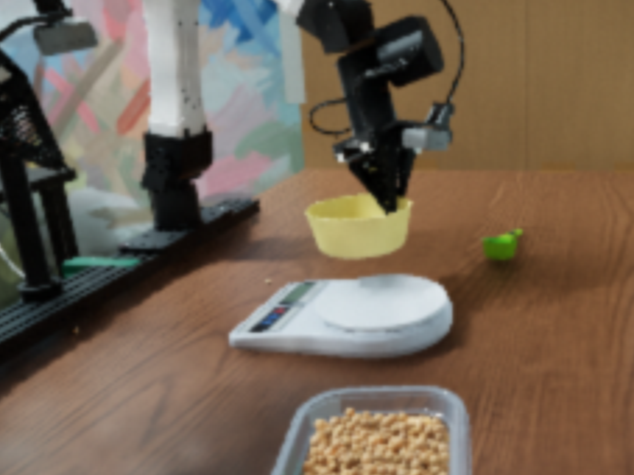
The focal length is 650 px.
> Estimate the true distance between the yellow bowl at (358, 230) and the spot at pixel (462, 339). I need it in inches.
6.3 inches
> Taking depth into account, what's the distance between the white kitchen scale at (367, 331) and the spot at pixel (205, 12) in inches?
44.9 inches
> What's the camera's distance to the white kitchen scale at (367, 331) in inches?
25.2 inches
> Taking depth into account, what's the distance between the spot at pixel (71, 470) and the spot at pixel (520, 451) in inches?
13.5 inches
